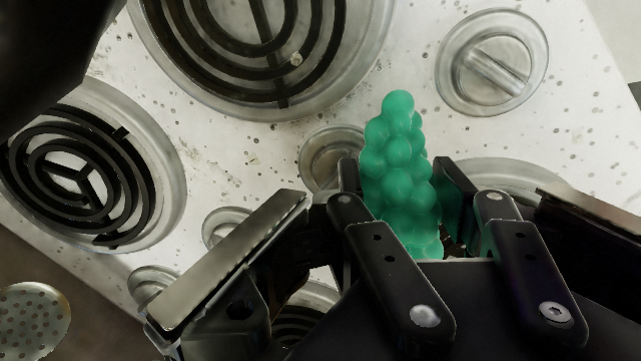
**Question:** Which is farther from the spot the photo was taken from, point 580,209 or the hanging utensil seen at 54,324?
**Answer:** the hanging utensil seen at 54,324

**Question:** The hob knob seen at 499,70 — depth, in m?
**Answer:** 0.172 m

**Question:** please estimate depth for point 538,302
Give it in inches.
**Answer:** 3.0 in

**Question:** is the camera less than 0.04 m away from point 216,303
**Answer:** no

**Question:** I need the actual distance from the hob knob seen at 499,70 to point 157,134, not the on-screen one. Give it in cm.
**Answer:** 18.9 cm

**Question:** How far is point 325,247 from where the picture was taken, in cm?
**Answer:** 12.4 cm

